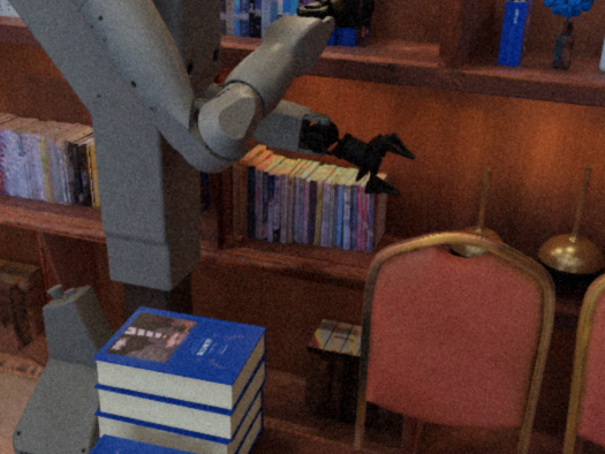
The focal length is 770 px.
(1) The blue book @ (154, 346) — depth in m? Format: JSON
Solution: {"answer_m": 1.13}
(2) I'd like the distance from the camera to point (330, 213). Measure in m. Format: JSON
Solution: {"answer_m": 2.19}
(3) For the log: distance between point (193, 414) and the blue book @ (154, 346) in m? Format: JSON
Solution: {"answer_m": 0.12}
